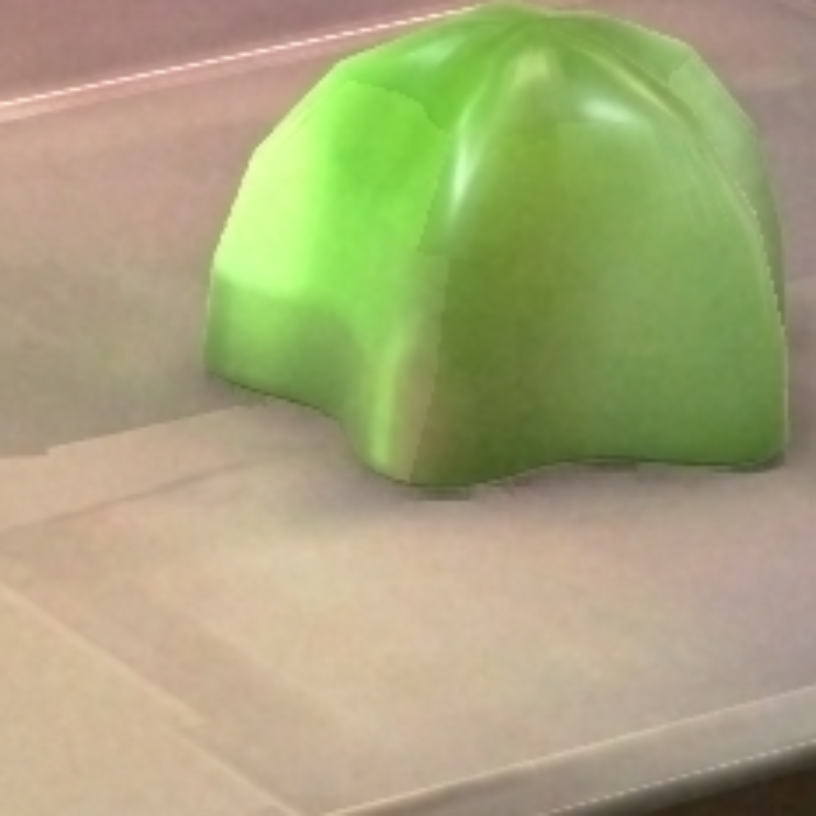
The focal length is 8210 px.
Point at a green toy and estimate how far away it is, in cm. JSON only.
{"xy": [558, 299], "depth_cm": 54.2}
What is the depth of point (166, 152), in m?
0.60
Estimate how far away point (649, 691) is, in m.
0.51
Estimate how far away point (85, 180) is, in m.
0.59
